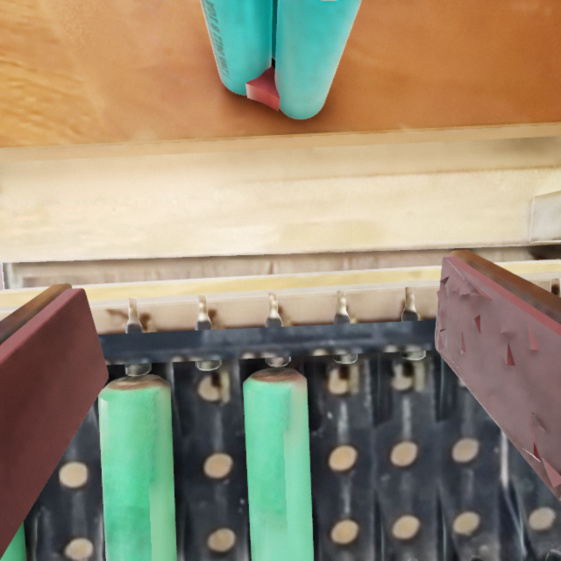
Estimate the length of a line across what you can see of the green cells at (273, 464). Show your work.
Real span ≈ 1.9 cm
Endpoints: (247, 465), (310, 463)
Apparent span = √((310 − 247)² + (465 − 463)²) = 63 px
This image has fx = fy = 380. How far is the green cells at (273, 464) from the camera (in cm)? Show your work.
Depth = focal length × real span / apparent span = 380 × 1.9 / 63 = 11.5 cm
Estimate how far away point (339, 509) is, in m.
0.13
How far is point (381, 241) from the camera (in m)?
0.18
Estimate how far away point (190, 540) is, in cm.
12.3
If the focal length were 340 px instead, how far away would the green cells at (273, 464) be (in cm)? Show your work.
Depth = focal length × real span / apparent span = 340 × 1.9 / 63 = 10.3 cm
